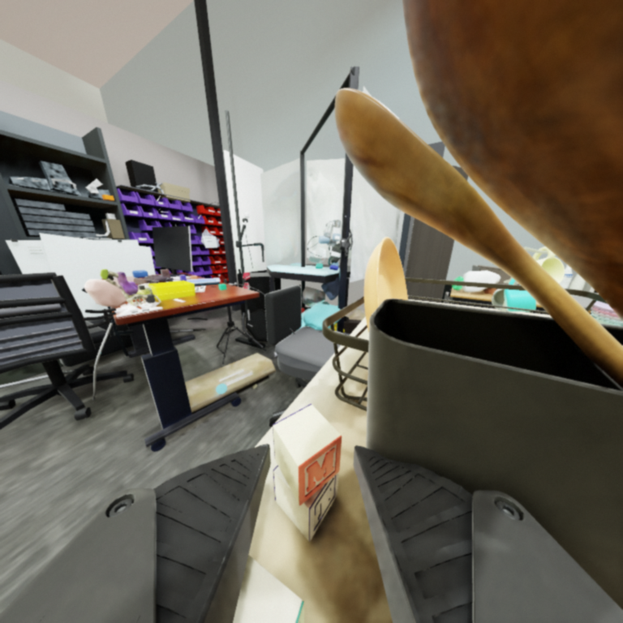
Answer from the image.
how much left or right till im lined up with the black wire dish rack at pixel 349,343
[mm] 28 millimetres right
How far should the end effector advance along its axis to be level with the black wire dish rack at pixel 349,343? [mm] 42 millimetres
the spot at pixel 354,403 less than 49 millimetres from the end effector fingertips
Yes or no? no
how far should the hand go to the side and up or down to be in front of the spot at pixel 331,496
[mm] 12 millimetres right / 47 millimetres down
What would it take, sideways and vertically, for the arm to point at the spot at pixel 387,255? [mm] 108 millimetres right / 134 millimetres up
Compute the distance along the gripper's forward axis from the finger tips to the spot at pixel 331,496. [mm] 10 millimetres
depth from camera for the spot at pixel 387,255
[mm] 277 millimetres
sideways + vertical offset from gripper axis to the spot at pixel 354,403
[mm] 40 millimetres right / 21 millimetres down
